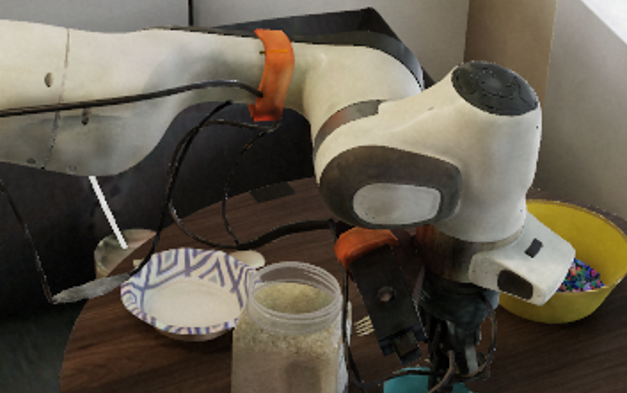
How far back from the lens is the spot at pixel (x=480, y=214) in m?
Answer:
1.32 m
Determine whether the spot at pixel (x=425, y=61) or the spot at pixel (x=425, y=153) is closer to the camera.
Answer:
The spot at pixel (x=425, y=153)
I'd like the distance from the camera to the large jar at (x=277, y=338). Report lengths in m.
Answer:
1.53 m
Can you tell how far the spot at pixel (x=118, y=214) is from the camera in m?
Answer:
2.85 m
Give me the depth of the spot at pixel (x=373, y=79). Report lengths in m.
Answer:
1.33 m
